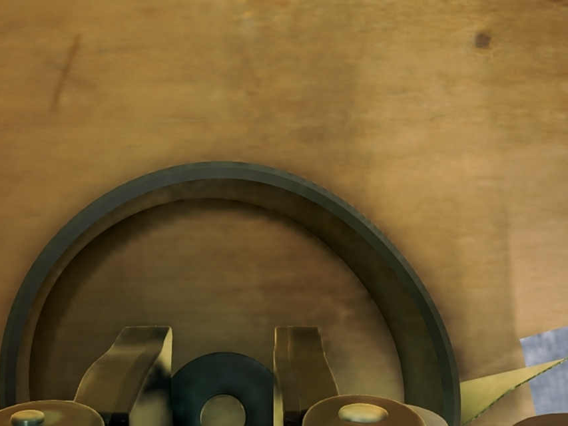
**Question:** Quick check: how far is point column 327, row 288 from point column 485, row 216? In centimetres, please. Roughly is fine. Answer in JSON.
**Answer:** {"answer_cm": 4}

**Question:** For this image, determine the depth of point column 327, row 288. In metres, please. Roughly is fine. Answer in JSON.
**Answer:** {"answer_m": 0.17}

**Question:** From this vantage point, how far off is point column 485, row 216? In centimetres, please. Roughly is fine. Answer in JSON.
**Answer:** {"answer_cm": 18}

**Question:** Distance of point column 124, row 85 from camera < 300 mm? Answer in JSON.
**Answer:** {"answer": true}

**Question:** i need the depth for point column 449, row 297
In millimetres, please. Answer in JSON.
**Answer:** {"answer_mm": 173}

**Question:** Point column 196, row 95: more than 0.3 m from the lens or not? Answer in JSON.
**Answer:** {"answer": false}

